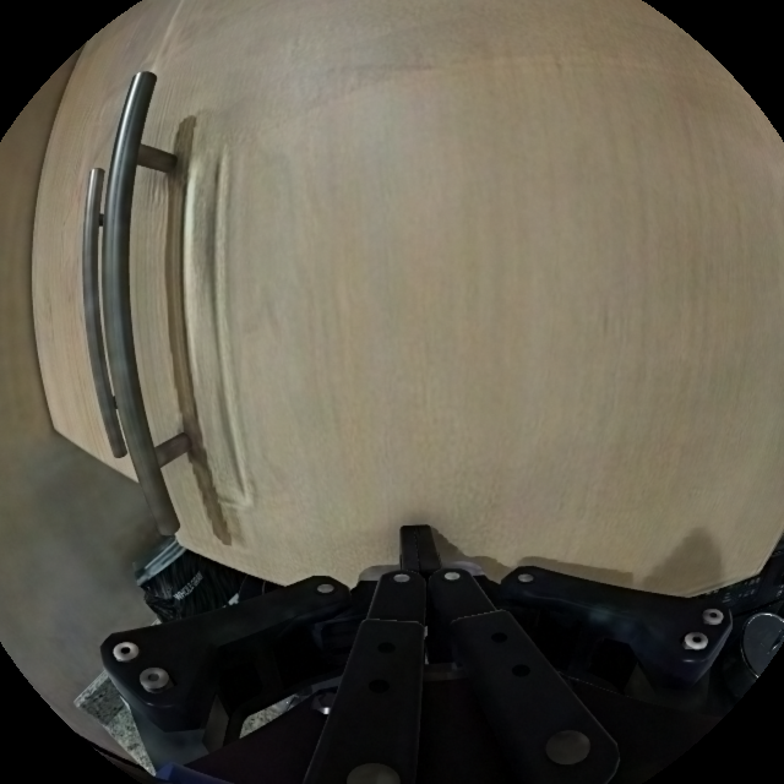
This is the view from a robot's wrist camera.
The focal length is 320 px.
Prompt: The gripper must shift which way to line up with the surface at <294, 554>, left or right?
A: right
B: left
Response: B

Prompt: Distance from the end of the fingers to the surface at <94, 245>, please.
A: 25.3 centimetres
B: 8.2 centimetres
C: 14.5 centimetres
D: 44.5 centimetres
Response: A

Prompt: How distant is the surface at <342, 537> from the gripper fingertips?
A: 2.0 centimetres
B: 3.2 centimetres
Response: B

Prompt: End effector frame, image vertical: up or down toward the surface at <294, 554>?
A: up
B: down
Response: B

